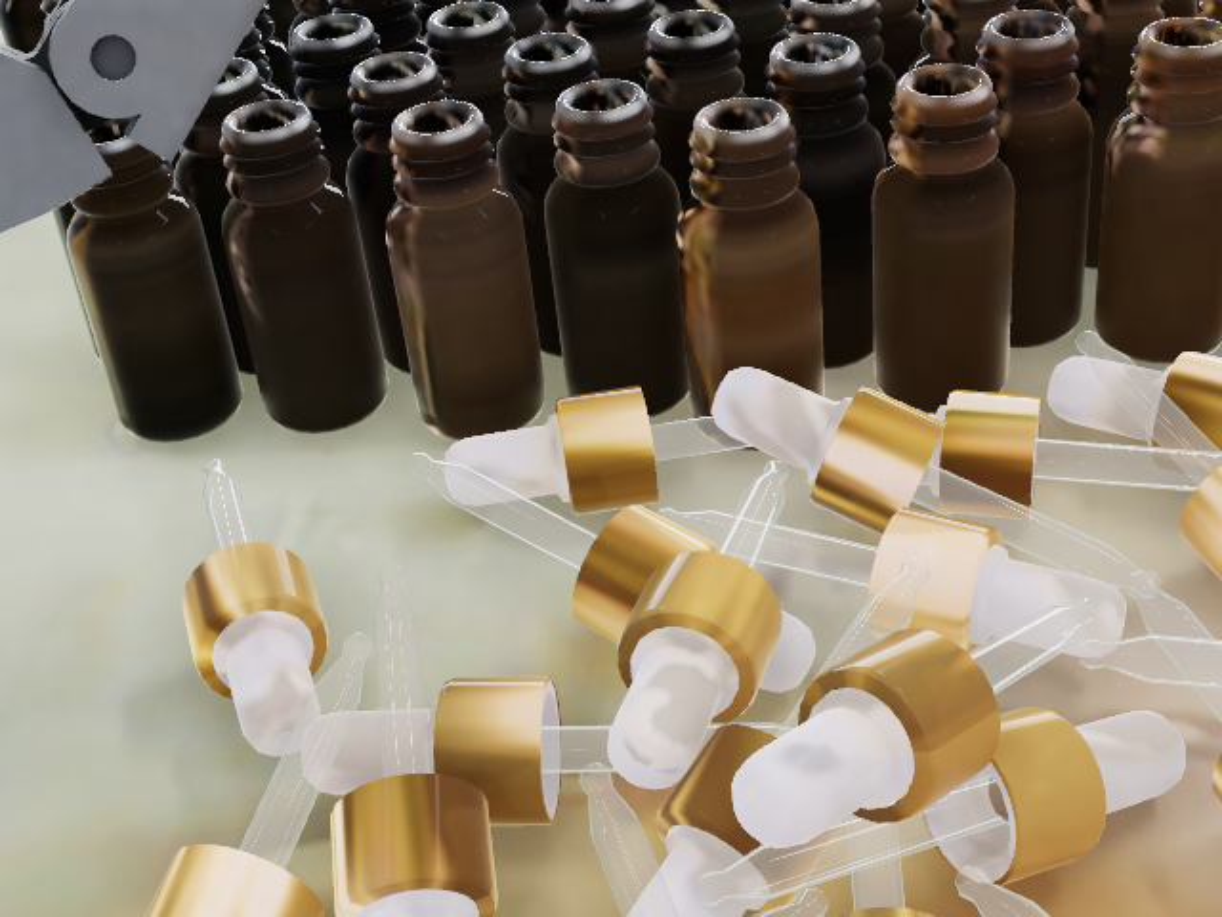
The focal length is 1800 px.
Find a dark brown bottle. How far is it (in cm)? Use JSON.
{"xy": [451, 209], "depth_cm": 30.1}
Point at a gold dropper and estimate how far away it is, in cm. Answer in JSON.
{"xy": [783, 421], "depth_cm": 27.5}
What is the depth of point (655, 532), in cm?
26.3
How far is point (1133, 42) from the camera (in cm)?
32.9
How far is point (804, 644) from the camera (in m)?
0.26
